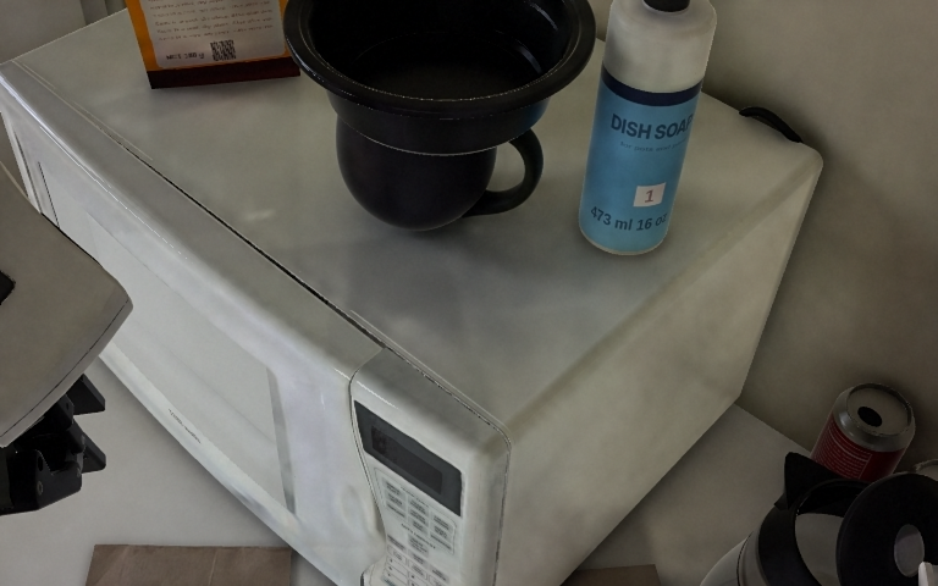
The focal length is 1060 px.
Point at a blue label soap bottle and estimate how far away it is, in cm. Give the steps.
Position in the image: (651, 40)
Opposite edges: (593, 116), (691, 132)
Apparent size = √((691 - 593)² + (132 - 116)²) = 99 px
Actual size ≈ 6.0 cm
Distance = focal length × actual size / apparent size = 1060 × 6.0 / 99 = 64.2 cm
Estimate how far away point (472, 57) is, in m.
0.67
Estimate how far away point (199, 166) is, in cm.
75.7
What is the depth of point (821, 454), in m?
0.91
